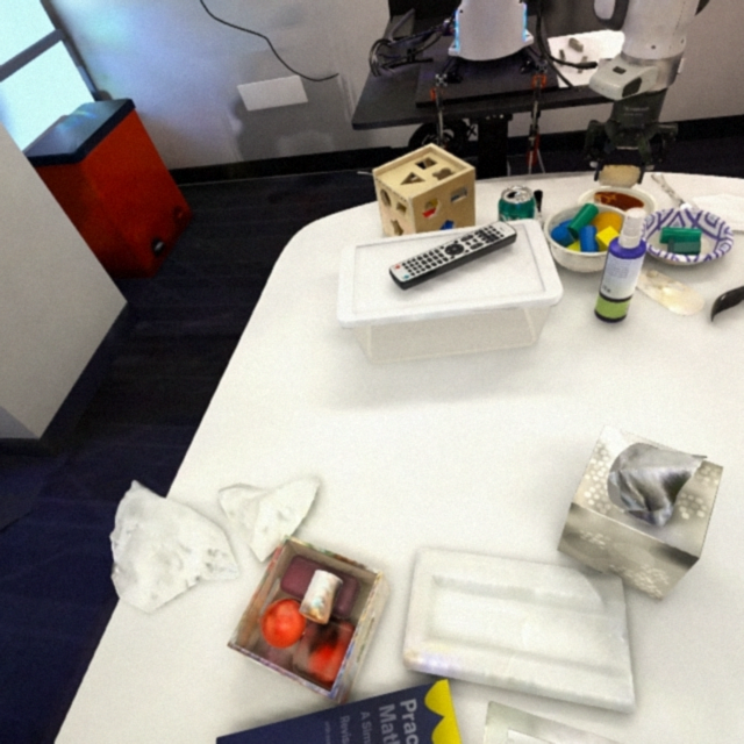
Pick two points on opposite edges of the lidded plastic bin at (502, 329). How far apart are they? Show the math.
Real span ≈ 28.7 cm
Edge pixels: (359, 345), (544, 323)
Apparent span = √((544 - 359)² + (345 - 323)²) = 186 px
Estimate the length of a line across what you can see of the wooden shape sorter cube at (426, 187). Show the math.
Real span ≈ 19.5 cm
Edge pixels: (376, 194), (475, 181)
Apparent span = √((475 - 376)² + (194 - 181)²) = 100 px
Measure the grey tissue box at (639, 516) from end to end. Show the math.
Real span ≈ 15.6 cm
Edge pixels: (620, 577), (662, 445)
Apparent span = √((662 - 620)² + (577 - 445)²) = 139 px
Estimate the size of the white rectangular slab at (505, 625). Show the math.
Real span ≈ 22.9 cm
Edge pixels: (409, 611), (628, 644)
Apparent span = √((628 - 409)² + (644 - 611)²) = 221 px
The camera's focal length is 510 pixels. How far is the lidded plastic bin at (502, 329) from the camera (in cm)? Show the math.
Depth = focal length · real span / apparent span = 510 · 28.7 / 186 = 78.7 cm
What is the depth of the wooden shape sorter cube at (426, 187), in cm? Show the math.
Depth = focal length · real span / apparent span = 510 · 19.5 / 100 = 99.5 cm
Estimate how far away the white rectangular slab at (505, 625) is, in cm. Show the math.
Depth = focal length · real span / apparent span = 510 · 22.9 / 221 = 52.8 cm
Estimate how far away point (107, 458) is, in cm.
177.8
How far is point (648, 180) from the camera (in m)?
1.051
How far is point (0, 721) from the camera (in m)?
1.286
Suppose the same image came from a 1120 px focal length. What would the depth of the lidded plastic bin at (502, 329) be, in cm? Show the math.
Depth = focal length · real span / apparent span = 1120 · 28.7 / 186 = 172.8 cm
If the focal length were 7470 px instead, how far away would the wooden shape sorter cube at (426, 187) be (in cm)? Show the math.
Depth = focal length · real span / apparent span = 7470 · 19.5 / 100 = 1456.7 cm
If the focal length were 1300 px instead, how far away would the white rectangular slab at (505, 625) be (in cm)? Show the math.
Depth = focal length · real span / apparent span = 1300 · 22.9 / 221 = 134.7 cm
